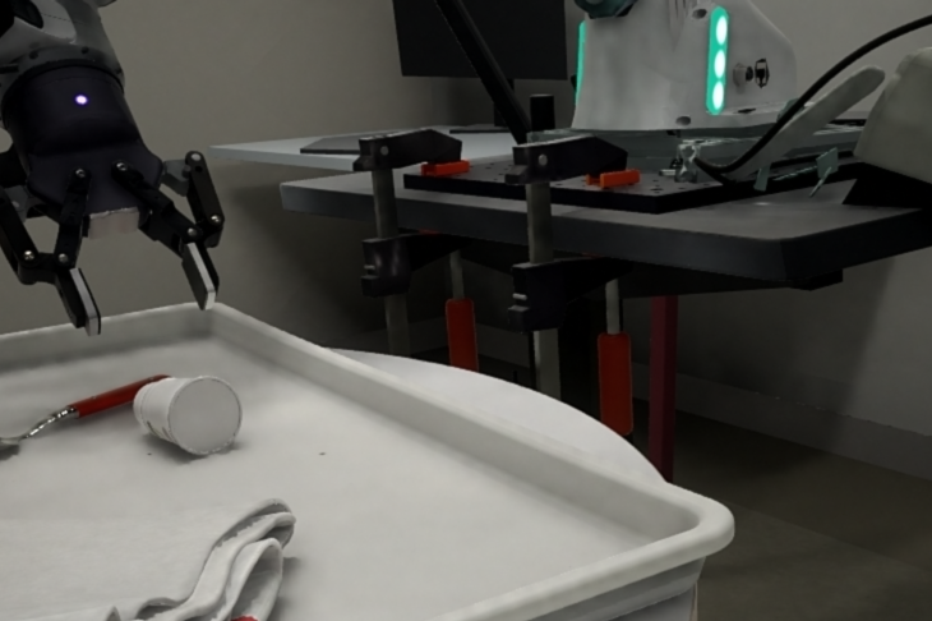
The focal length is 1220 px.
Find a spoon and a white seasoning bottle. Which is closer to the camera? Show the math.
Spoon: at (116, 398), depth ≈ 80.9 cm
White seasoning bottle: at (187, 405), depth ≈ 69.6 cm
Compare the depths: 69.6 < 80.9
Closer to the camera: white seasoning bottle
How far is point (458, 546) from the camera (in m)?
0.562
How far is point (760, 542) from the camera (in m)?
2.387
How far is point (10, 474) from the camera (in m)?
0.693
